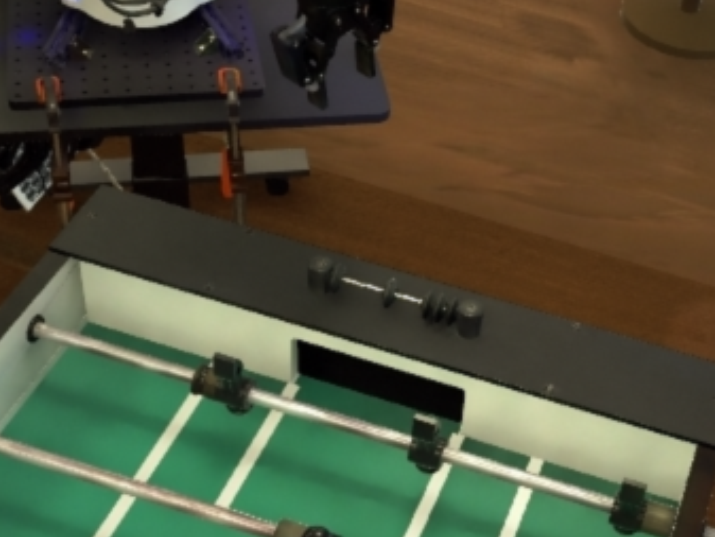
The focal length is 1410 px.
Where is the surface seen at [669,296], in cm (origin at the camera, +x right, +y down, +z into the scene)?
(62.1, 5.4, 276.4)

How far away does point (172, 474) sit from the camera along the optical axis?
1.46 metres

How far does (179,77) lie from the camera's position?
1.79 meters

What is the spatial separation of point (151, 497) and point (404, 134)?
1874 mm

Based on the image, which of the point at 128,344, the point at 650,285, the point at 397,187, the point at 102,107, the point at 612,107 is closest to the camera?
the point at 128,344

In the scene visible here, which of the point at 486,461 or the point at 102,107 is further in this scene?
the point at 102,107

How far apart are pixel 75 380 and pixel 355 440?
0.31 metres

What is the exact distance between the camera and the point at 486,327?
1.46m

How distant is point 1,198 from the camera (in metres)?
2.86

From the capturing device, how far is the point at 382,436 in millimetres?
1397

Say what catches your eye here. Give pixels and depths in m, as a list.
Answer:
- foosball rod (419,444): 1.366 m

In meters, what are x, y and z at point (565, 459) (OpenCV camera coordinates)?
(0.218, 0.202, 1.469)

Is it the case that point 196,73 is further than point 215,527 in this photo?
Yes

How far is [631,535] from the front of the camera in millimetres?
1411

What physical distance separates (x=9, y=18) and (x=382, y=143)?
1315 mm

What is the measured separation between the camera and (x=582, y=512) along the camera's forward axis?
1.43 meters

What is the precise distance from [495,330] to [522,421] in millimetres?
99

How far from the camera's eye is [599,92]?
10.733ft
